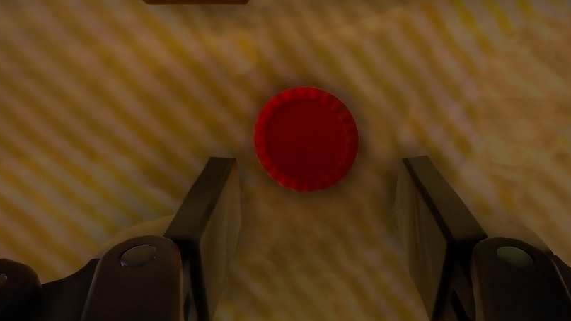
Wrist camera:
In this image, the depth of the red disc at (313, 130) is roughly 11.6 centimeters.
From where the picture was taken, the point at (155, 78) is about 11.4 centimeters away.
Relative to the camera, the point at (415, 90) sits at a depth of 11.8 centimeters.
The distance between the lens and the point at (497, 146) is 11.9 centimeters.
Straight-line distance, the point at (155, 78) to the red disc at (313, 130): 4.9 centimeters.
The point at (237, 3) appears at a camera distance of 7.7 centimeters.
The depth of the point at (262, 110) is 11.5 centimeters.
The camera's distance to the point at (384, 290) comes out to 12.6 centimeters.
